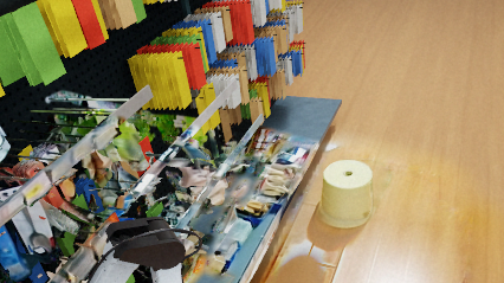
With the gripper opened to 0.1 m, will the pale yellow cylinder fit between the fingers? no
